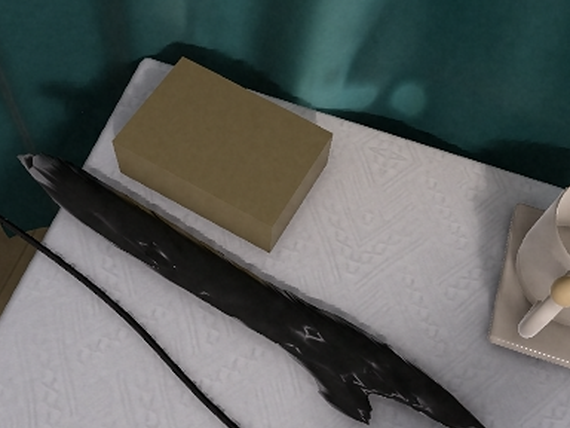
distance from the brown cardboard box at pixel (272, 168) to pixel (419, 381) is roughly 8.6 in
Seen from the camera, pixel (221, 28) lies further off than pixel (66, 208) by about 4.2 in.
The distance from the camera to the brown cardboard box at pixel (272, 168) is 25.4 in.
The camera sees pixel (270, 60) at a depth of 29.7 in.
